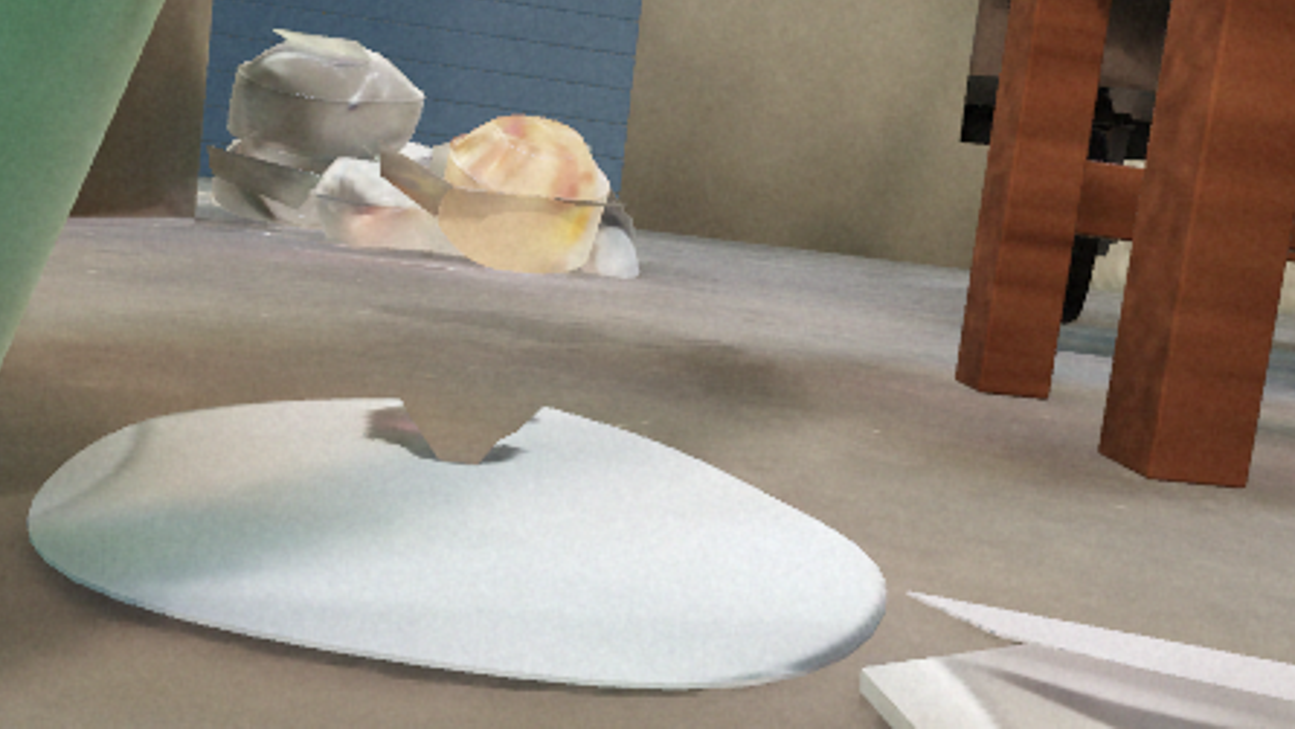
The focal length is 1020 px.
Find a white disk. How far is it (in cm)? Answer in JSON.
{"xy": [442, 588], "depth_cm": 18.8}
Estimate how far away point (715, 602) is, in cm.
20.2
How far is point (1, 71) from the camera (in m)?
0.144
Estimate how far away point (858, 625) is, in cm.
19.9
